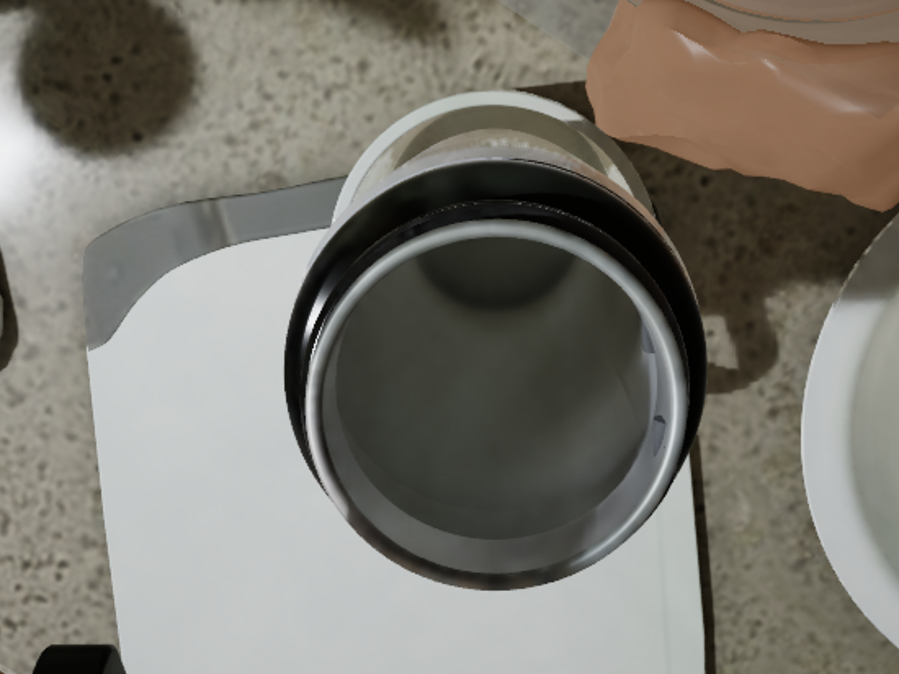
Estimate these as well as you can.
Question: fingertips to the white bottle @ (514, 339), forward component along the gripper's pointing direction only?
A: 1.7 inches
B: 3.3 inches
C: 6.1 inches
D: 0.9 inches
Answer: C

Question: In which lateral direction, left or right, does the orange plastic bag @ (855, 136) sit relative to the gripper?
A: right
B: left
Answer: A

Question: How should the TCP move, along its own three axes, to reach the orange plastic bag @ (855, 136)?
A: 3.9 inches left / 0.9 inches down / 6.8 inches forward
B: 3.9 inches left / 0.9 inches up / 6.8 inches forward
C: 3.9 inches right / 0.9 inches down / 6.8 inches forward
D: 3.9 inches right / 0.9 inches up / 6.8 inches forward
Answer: C

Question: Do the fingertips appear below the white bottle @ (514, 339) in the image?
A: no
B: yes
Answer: B

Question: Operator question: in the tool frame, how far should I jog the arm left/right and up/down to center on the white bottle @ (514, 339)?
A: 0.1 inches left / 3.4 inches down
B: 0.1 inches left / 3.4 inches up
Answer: A

